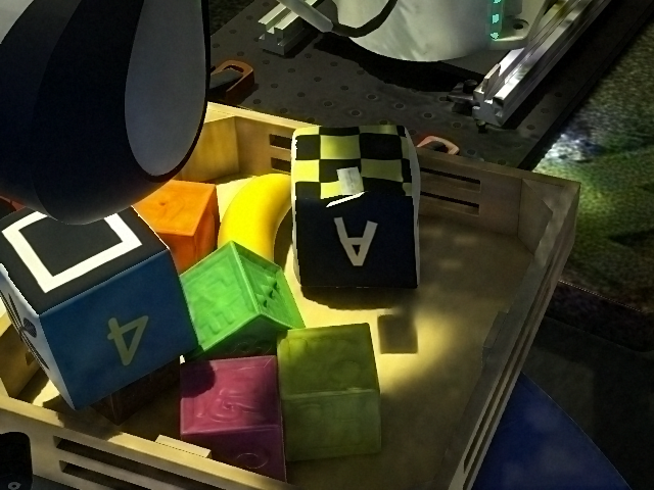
In this image, the depth of the lime block at (330, 409) is roughly 722 mm.
The z-distance from the camera to the surface at (455, 47) is 1048 mm.
A straight line from the surface at (361, 304) to the surface at (455, 47) would be 295 mm long.
Measured from the camera, the surface at (501, 266) is 864 mm away.
